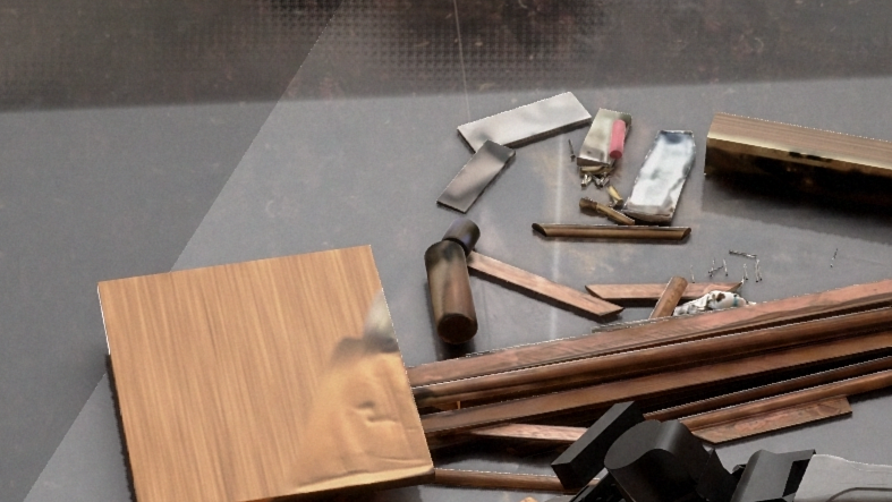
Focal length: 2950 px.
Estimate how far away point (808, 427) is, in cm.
288.3
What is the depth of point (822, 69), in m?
3.278
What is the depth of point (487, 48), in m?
3.321
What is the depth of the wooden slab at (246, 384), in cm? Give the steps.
Real span ≈ 27.9 cm
Opposite edges: (119, 403), (403, 362)
Span in pixels = sqrt((403 - 119)^2 + (403 - 362)^2) = 287 px
Distance = focal length * real span / span in pixels = 2950 * 27.9 / 287 = 286.8 cm
